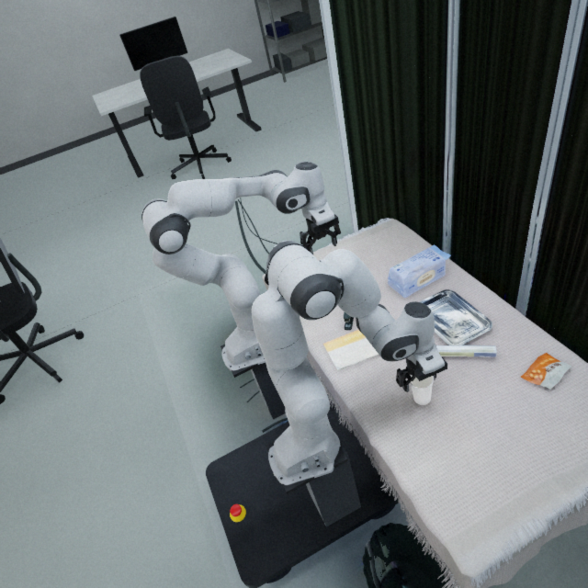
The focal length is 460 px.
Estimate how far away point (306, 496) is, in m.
1.91
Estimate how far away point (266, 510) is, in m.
1.90
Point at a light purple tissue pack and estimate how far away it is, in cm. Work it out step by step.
Position in the image: (400, 280)
Endpoints: (391, 286), (449, 253)
Apparent size = √((449 − 391)² + (286 − 253)²) = 67 px
Physical size ≈ 26.0 cm
Distance = focal length × physical size / apparent size = 460 × 26.0 / 67 = 178.5 cm
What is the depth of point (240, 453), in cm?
211.6
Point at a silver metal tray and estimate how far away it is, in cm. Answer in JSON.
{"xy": [462, 325], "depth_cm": 167.6}
